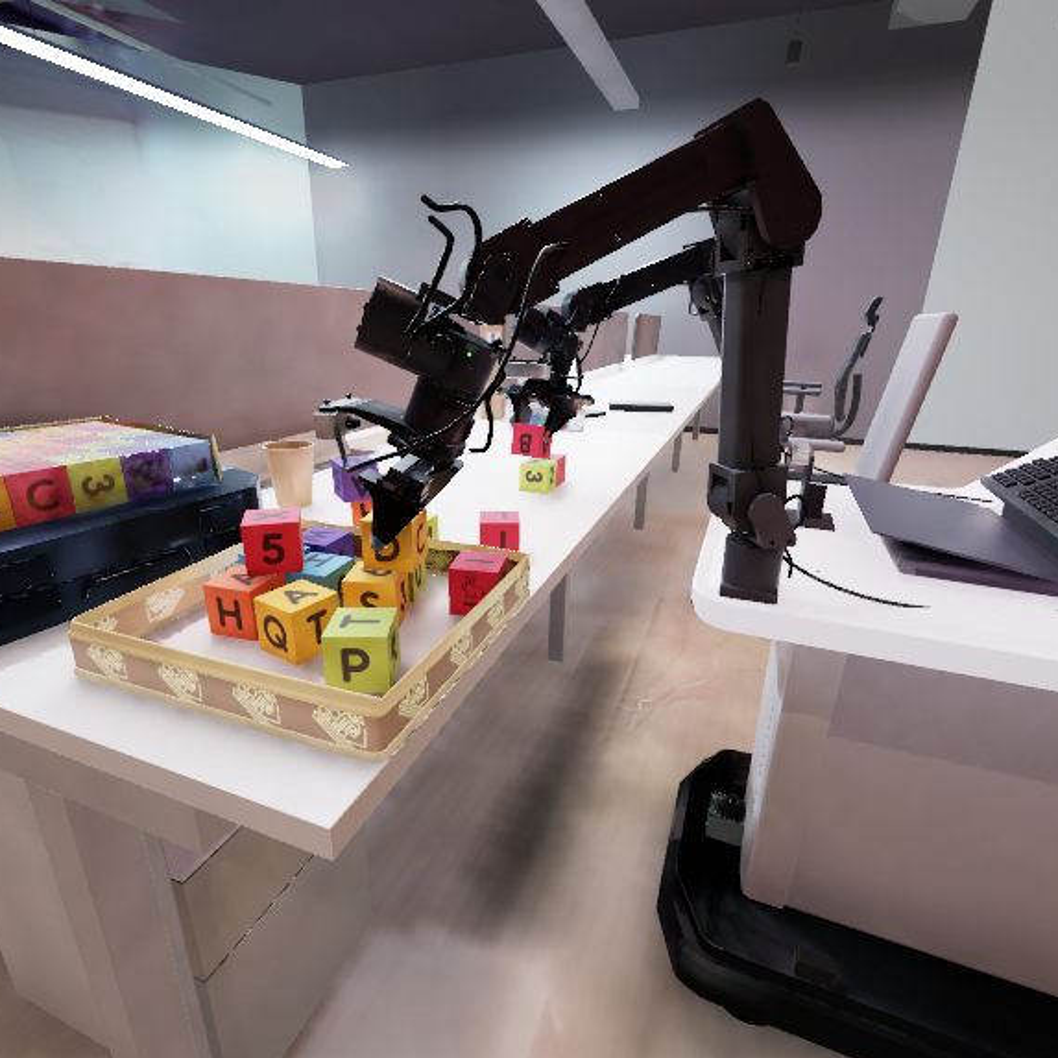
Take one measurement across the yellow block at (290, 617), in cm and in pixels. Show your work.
True size ≈ 7.2 cm
Edges: (276, 657), (304, 579)
Size in the image = √((304 - 276)² + (657 - 579)²) = 83 px
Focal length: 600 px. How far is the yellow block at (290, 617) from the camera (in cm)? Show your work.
Distance = focal length · true size / size in the image = 600 · 7.2 / 83 = 52.0 cm
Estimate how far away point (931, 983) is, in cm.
87.3
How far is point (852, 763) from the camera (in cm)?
85.7
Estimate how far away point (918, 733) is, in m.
0.809
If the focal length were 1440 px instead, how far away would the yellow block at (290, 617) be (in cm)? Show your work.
Distance = focal length · true size / size in the image = 1440 · 7.2 / 83 = 124.9 cm
